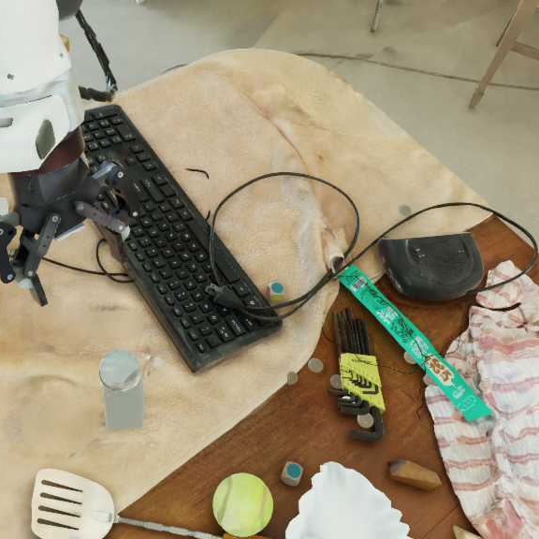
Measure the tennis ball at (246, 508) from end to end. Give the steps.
Physical size ≈ 6.2 cm
Edges: (220, 482), (264, 526)
Apparent size = √((264 - 220)² + (526 - 482)²) = 62 px
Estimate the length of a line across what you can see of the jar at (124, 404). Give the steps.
Physical size ≈ 4.3 cm
Edges: (104, 407), (143, 402)
Apparent size = √((143 - 104)² + (407 - 402)²) = 39 px
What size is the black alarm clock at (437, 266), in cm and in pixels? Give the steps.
Physical size ≈ 13.3 cm
Edges: (385, 270), (482, 263)
Apparent size = √((482 - 385)² + (270 - 263)²) = 97 px
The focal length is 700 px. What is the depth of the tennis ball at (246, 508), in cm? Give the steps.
Depth = focal length × physical size / apparent size = 700 × 6.2 / 62 = 70.0 cm
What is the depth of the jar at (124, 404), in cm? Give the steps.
Depth = focal length × physical size / apparent size = 700 × 4.3 / 39 = 77.2 cm
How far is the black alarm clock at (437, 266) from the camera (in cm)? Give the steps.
Depth = focal length × physical size / apparent size = 700 × 13.3 / 97 = 96.0 cm
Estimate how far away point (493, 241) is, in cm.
103.4
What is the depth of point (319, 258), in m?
0.930
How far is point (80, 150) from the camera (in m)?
0.593
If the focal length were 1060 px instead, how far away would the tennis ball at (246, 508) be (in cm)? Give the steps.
Depth = focal length × physical size / apparent size = 1060 × 6.2 / 62 = 106.0 cm
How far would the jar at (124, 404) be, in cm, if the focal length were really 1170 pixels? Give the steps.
Depth = focal length × physical size / apparent size = 1170 × 4.3 / 39 = 129.0 cm
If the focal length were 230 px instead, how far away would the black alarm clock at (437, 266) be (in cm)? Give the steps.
Depth = focal length × physical size / apparent size = 230 × 13.3 / 97 = 31.5 cm
